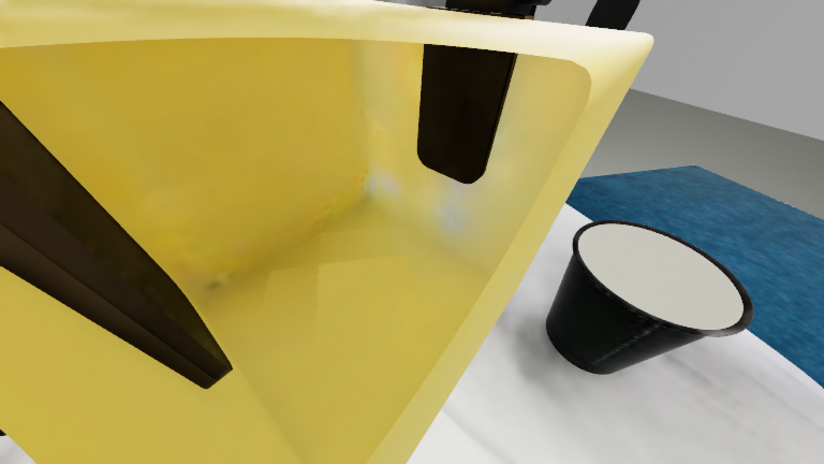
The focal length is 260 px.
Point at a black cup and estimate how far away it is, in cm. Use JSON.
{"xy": [632, 295], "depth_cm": 20.6}
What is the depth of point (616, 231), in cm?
19.2
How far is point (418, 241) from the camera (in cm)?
10.2
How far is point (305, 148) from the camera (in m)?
0.080
